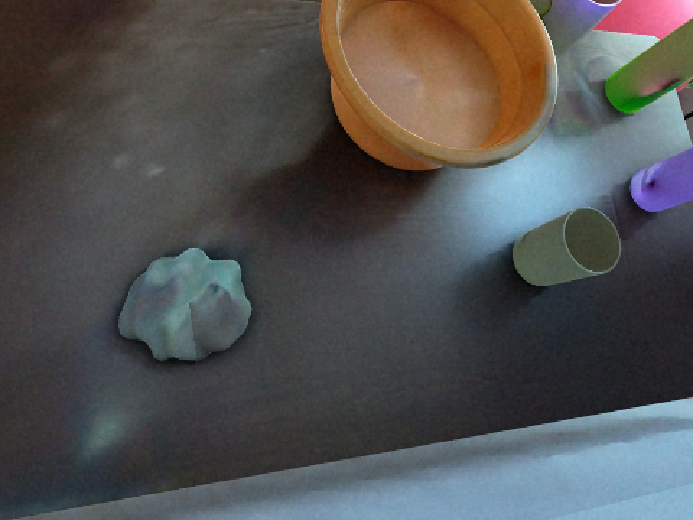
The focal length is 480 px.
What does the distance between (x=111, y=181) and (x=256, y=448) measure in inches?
13.06

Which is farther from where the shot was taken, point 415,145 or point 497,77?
point 497,77

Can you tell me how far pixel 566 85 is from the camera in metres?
0.766

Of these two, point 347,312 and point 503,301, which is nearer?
point 347,312

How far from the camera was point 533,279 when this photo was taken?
637 mm

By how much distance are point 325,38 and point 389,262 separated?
0.875ft

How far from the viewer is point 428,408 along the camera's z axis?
57.1 cm

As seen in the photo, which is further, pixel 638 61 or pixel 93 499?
pixel 638 61

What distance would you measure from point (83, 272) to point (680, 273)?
2.690 feet

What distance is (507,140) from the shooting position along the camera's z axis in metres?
0.549

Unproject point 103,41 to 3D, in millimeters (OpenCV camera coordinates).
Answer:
(-289, -260, 551)

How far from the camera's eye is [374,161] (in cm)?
62.7

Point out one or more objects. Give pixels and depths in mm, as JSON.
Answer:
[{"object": "crumpled cloth", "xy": [202, 305], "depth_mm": 479}, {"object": "green tumbler", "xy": [592, 244], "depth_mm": 623}]

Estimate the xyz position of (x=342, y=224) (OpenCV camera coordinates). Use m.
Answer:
(-0.005, -0.044, 0.592)

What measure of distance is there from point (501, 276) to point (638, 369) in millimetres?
236

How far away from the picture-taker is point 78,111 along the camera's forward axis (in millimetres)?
523

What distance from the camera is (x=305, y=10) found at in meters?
0.649

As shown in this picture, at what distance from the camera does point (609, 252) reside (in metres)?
0.598
